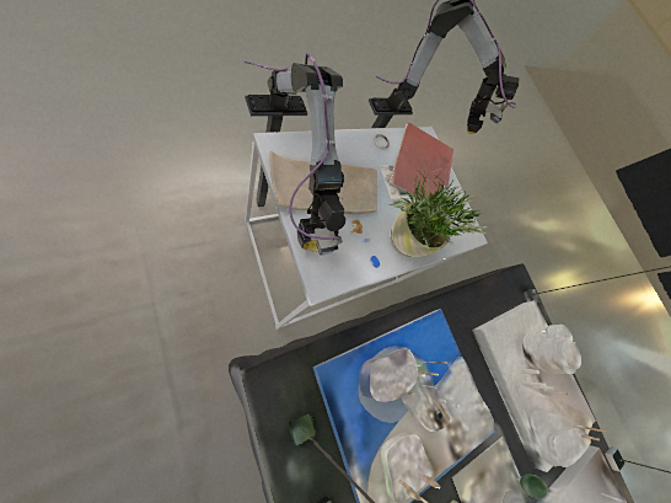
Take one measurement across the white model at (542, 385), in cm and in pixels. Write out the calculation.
Real size ≈ 26.6 cm
Edges: (504, 403), (576, 371)
Size in the image = √((576 - 504)² + (403 - 371)²) = 79 px
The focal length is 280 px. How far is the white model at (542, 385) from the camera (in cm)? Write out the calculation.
Depth = focal length · real size / size in the image = 280 · 26.6 / 79 = 94.3 cm
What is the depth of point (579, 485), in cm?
96.7
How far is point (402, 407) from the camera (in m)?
0.838
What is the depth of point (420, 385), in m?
0.874
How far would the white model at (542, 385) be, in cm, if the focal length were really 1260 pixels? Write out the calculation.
Depth = focal length · real size / size in the image = 1260 · 26.6 / 79 = 424.3 cm
